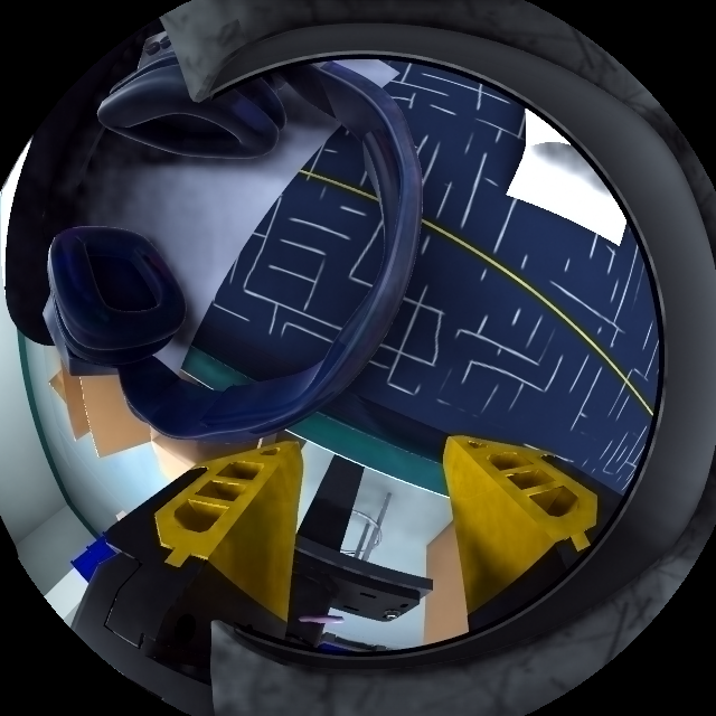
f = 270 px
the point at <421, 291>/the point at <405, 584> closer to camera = the point at <421, 291>
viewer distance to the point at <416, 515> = 105.8 cm
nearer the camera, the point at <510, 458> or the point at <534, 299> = the point at <510, 458>
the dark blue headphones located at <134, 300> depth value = 11.6 cm
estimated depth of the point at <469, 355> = 12.6 cm
